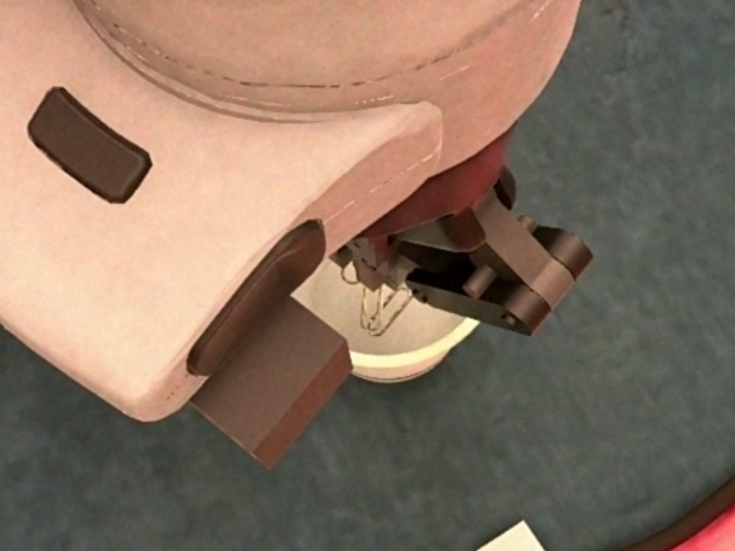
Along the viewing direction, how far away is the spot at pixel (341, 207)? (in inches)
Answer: 7.6 in
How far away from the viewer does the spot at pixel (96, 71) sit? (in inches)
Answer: 7.4 in
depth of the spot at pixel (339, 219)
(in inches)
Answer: 7.8 in
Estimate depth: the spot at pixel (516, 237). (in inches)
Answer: 11.4 in
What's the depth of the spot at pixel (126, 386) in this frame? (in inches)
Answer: 7.4 in
